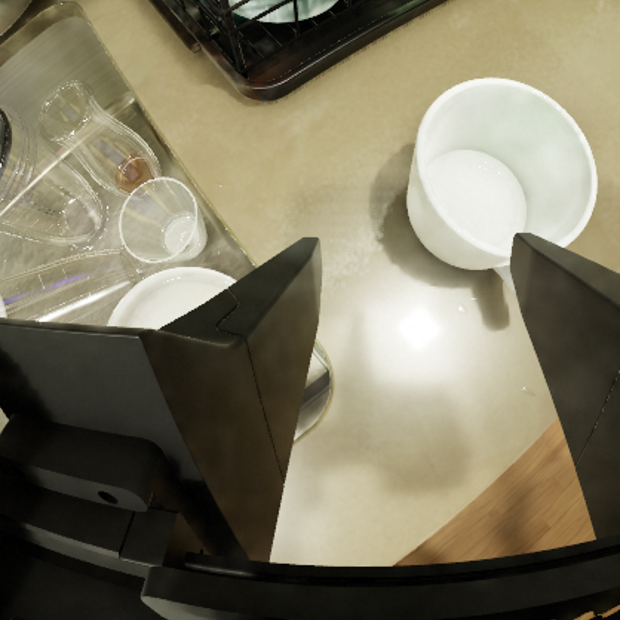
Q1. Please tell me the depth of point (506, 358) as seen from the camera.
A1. 23.7 cm

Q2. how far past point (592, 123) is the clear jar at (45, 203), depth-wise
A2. 8.4 cm

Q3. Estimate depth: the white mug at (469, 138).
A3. 22.8 cm

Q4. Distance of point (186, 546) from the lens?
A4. 4.6 cm

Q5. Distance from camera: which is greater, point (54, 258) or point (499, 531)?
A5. Point (499, 531)

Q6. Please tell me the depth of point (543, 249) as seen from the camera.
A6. 8.6 cm

